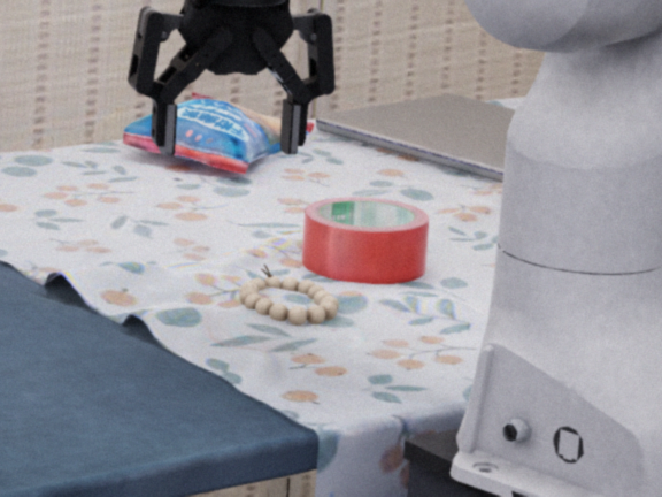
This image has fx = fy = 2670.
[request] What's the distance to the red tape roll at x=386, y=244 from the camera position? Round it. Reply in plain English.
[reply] The depth of the red tape roll at x=386, y=244 is 210 cm.
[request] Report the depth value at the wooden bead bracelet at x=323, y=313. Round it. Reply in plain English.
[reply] Measured from the camera, the wooden bead bracelet at x=323, y=313 is 200 cm away.
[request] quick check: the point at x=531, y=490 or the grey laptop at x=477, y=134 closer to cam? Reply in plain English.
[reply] In the depth comparison of the point at x=531, y=490 and the grey laptop at x=477, y=134, the closer one is the point at x=531, y=490.
